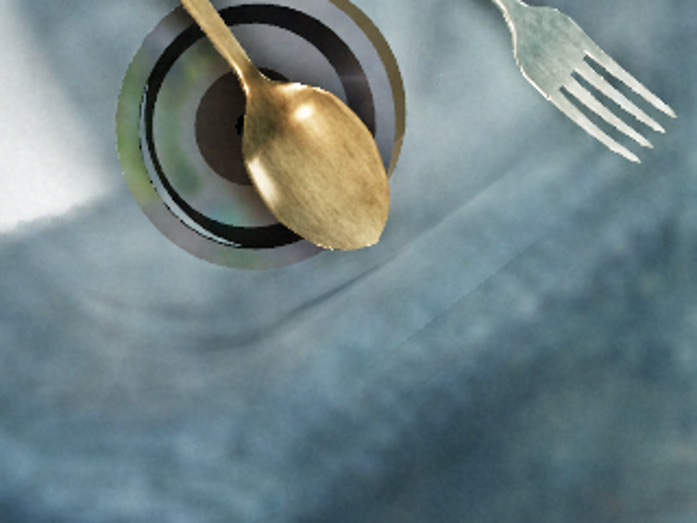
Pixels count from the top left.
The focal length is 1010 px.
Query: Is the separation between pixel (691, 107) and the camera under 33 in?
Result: Yes.
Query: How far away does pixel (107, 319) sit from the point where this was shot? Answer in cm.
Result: Approx. 30.9 cm.
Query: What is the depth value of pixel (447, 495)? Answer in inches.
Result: Approx. 11.3 in.
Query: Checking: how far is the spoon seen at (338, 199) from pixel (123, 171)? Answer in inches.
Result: Approx. 2.7 in.
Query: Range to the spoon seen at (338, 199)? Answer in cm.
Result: Approx. 32.6 cm.
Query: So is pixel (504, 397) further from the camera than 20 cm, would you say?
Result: Yes.
